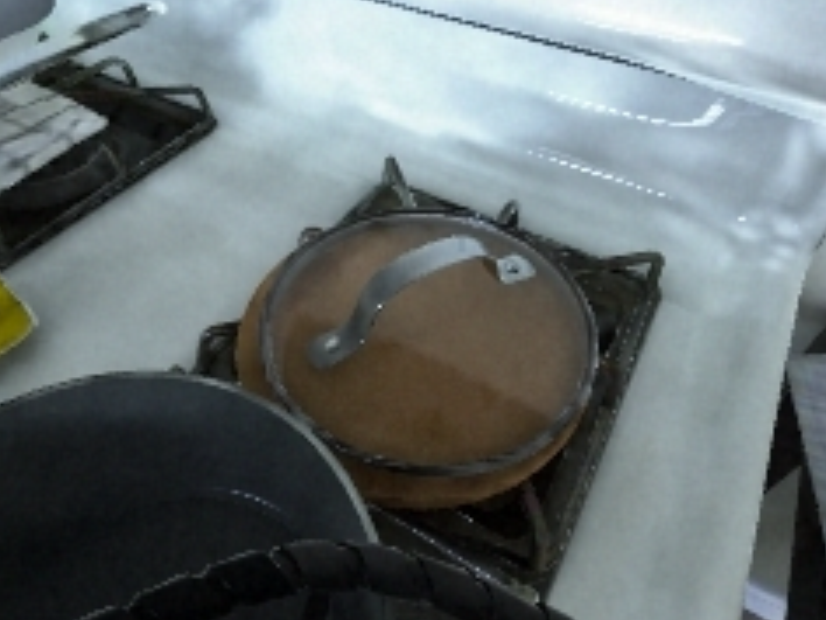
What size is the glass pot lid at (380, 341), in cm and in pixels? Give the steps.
Physical size: about 16.3 cm
Opposite edges: (259, 341), (597, 341)
Size in pixels = 597 - 259 = 338 px
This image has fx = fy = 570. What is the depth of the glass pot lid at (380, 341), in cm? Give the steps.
Depth = focal length * physical size / size in pixels = 570 * 16.3 / 338 = 27.5 cm
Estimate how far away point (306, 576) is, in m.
0.125
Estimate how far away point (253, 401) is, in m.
0.183
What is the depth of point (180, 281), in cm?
38.0
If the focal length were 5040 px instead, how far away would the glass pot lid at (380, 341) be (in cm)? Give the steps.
Depth = focal length * physical size / size in pixels = 5040 * 16.3 / 338 = 243.1 cm
